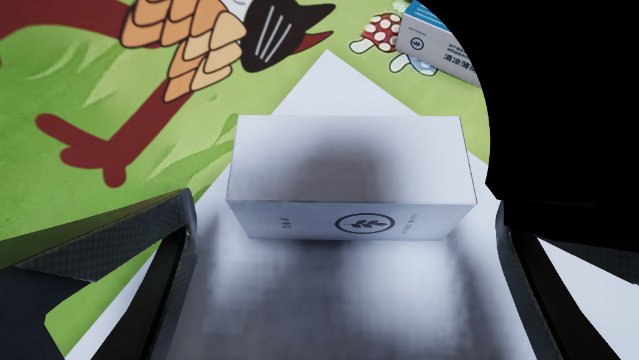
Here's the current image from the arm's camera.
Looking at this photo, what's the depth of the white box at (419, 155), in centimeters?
12.2 cm
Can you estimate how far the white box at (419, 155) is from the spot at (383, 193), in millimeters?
19 mm
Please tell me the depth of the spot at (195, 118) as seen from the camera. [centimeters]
19.1 cm
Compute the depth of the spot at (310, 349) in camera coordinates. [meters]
0.131 m
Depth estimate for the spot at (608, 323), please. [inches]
5.3 in
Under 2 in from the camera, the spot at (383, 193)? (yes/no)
No
